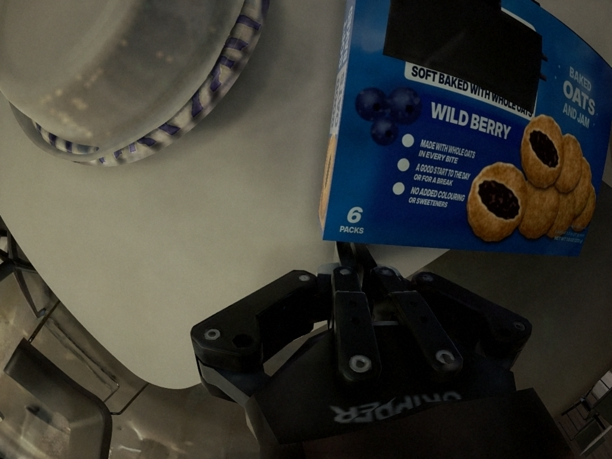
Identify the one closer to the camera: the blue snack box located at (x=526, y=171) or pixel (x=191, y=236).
the blue snack box located at (x=526, y=171)
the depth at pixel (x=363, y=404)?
6.3 centimeters
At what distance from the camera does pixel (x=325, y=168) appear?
14.9 centimeters
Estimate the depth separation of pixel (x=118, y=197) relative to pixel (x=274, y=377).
8.2 centimeters
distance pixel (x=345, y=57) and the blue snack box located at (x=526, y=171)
11.0 centimeters
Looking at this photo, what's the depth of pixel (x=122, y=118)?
10.1 centimeters
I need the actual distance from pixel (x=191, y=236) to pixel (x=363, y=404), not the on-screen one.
13.9 centimeters
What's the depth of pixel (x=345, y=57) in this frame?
11.0 centimeters
